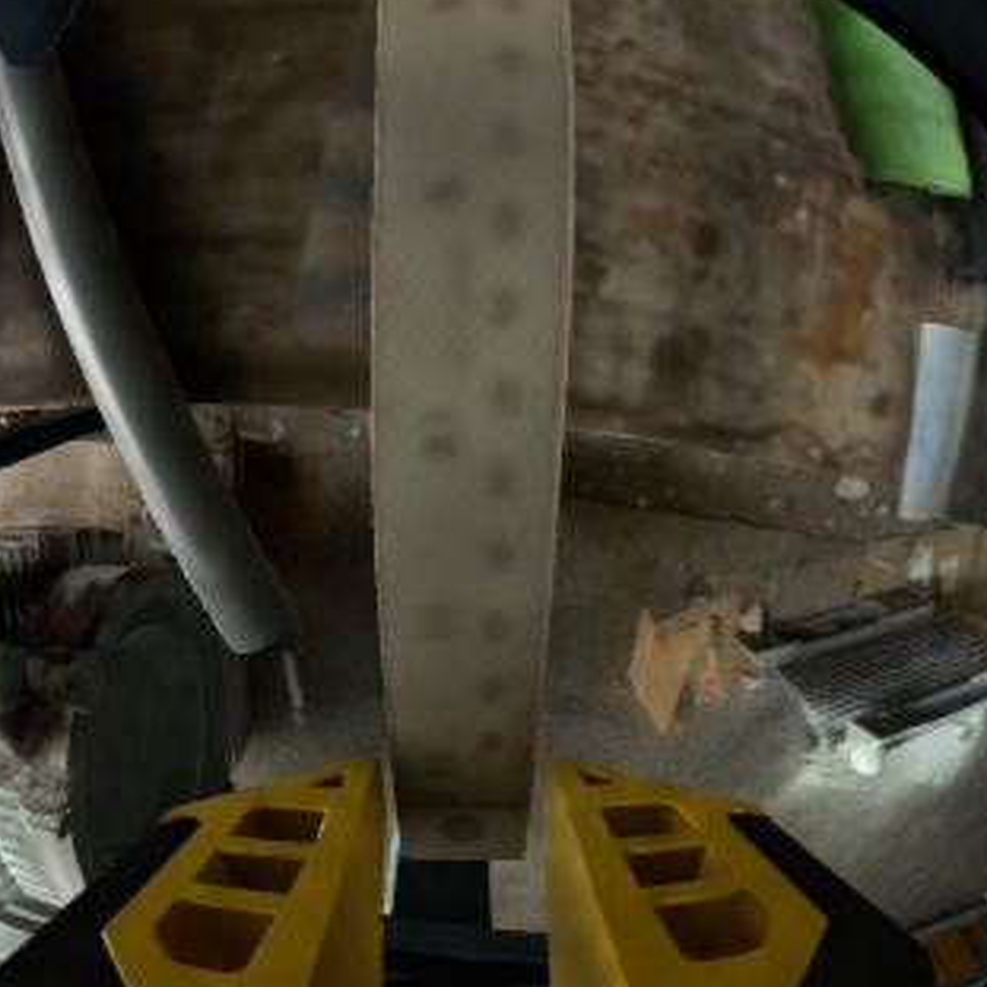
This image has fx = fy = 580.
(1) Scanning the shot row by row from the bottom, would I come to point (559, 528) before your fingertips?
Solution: No
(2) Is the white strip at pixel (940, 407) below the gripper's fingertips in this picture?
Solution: No
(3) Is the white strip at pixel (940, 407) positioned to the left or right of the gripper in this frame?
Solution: Right
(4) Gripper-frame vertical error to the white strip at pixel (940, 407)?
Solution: 6.2 centimetres up
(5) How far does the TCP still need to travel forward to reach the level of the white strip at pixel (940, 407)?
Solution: Around 4.2 centimetres
